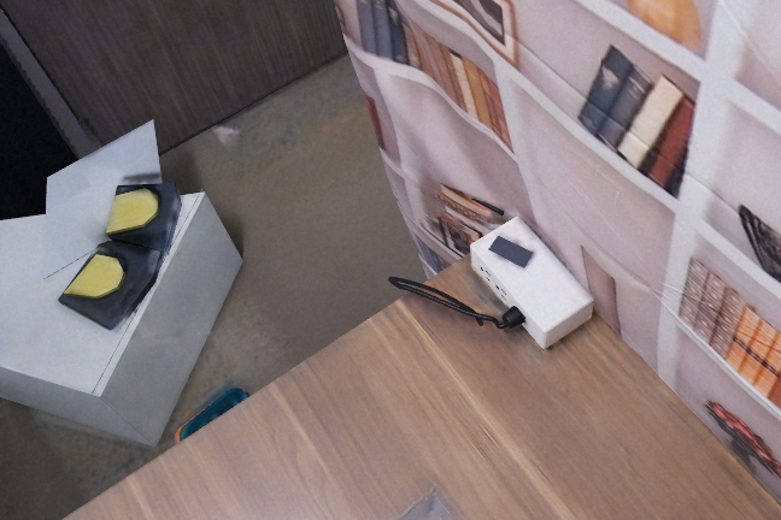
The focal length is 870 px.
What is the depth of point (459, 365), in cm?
95.9
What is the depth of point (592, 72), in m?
0.621
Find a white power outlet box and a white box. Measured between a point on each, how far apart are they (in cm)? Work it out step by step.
White power outlet box: pixel (527, 260), depth ≈ 96.6 cm
White box: pixel (139, 265), depth ≈ 172.2 cm
Difference across the image ≈ 71.6 cm
Depth difference = 172.2 − 96.6 = 75.6 cm
Distance = √(difference across the image² + depth difference²) = √(71.6² + 75.6²) = 104.1 cm
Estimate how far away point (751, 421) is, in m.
0.771
